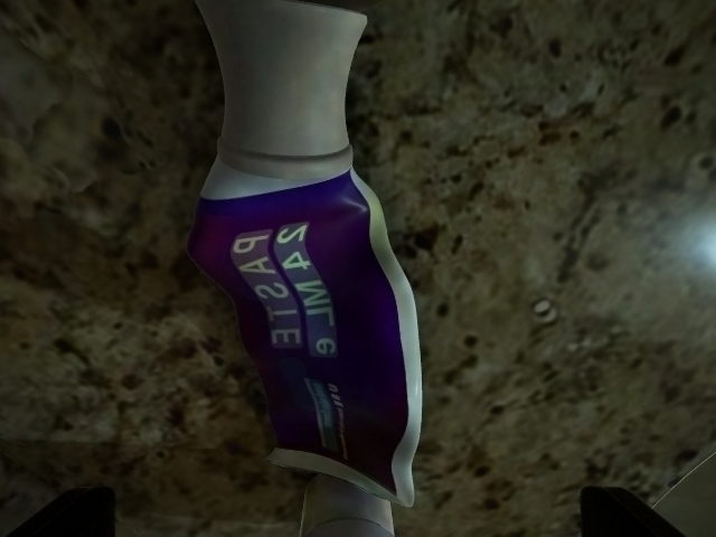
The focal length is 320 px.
Operator: Is the target, pixel <118, 365>, left or right of where the fingers are? Reply in plain English.
Robot: Relative to the gripper, pixel <118, 365> is on the left.
Operator: Work out how the tool tip must move in its own frame to touch the toothpaste tube seen at <335, 301>. Reply in plain English.
Robot: For the tool tip to get to the toothpaste tube seen at <335, 301>, move it 0.005 m to the left, 0.036 m up and 0.026 m forward.
Operator: Is pixel <425, 237> less than 0.1 m from where the fingers end? Yes or no?
Robot: yes
Operator: Must the jaws be moved left so they line up with pixel <252, 498>? Yes or no?
Robot: yes
Operator: Forward gap along the gripper's axis between gripper tips and pixel <118, 365>? Reply in plain English.
Robot: The approach-axis offset between the TCP and pixel <118, 365> is 0.048 m.
Operator: Teleop check — nudging the hand 0.03 m forward, would it still be short of pixel <252, 498>? Yes or no?
Robot: yes
